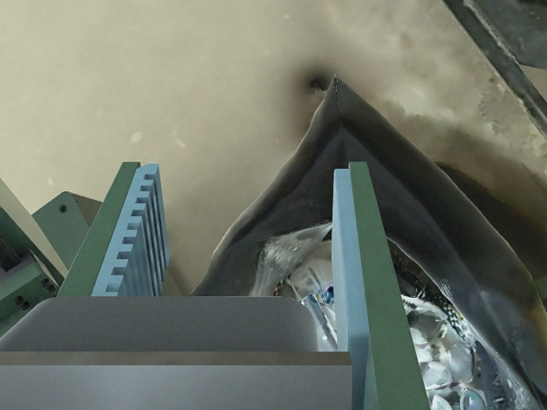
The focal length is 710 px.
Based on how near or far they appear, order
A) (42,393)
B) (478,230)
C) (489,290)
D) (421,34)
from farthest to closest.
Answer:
(421,34), (478,230), (489,290), (42,393)

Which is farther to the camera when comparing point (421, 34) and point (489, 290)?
point (421, 34)

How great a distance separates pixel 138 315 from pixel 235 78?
46.39 inches

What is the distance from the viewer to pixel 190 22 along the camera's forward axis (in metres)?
1.25

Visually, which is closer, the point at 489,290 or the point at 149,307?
the point at 149,307

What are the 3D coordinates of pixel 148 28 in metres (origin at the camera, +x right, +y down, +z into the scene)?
(-0.226, -0.319, 1.274)

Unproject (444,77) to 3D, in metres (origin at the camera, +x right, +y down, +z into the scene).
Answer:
(0.272, -0.203, 1.106)

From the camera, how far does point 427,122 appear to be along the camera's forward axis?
1.10m

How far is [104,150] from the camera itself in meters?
1.26

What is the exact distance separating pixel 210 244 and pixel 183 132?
0.663ft

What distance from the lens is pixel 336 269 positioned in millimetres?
134

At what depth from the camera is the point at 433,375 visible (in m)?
0.71

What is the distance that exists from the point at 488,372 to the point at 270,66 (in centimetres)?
66.2

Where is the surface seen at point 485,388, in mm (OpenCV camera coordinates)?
(216, 187, 725)

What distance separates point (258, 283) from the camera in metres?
0.69

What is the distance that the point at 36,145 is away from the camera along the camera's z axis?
4.274 feet

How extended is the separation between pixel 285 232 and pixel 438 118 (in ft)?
1.65

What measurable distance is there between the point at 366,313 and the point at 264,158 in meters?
1.07

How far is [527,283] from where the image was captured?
2.158ft

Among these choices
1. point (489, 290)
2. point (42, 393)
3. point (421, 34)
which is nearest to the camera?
point (42, 393)

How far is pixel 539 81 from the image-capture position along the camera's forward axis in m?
1.06

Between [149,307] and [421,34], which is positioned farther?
[421,34]

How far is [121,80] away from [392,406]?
1242 mm
